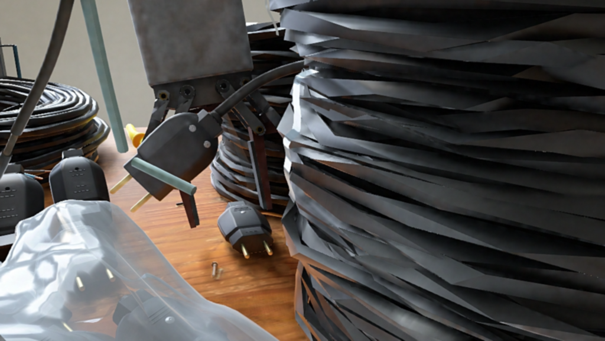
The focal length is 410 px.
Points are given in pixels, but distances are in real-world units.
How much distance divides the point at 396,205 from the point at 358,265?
0.169 feet

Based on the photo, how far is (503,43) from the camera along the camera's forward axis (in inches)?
4.51

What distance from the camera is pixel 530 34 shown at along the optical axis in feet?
0.365

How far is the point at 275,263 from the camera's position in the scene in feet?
1.102

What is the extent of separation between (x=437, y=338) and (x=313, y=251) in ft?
0.236

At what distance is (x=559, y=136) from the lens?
0.122m

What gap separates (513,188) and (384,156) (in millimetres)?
44

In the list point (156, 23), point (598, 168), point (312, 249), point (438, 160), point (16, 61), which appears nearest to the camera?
point (598, 168)

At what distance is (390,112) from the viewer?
0.515 ft

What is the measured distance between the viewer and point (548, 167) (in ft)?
0.415

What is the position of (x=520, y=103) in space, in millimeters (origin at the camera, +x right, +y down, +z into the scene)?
(67, -20, 126)

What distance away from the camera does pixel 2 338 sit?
0.081 metres

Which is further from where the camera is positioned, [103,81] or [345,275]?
[345,275]

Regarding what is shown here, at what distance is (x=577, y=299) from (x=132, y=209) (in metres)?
0.261

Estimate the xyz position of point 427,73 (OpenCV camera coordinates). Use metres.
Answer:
(0.042, -0.033, 0.138)

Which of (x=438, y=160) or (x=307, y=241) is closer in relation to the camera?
(x=438, y=160)

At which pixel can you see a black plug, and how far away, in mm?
(251, 237), 337 mm

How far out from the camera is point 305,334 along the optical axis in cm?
24.7
